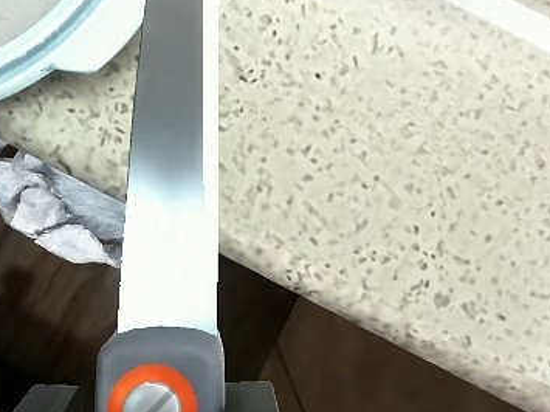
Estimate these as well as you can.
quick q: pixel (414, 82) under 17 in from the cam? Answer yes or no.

yes

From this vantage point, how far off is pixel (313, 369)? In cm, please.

71.6 cm

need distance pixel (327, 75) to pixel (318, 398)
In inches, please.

21.9 in

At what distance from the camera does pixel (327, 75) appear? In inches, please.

7.0 in

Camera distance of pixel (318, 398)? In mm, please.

656 mm

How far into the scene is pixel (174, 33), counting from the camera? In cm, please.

7.3 cm

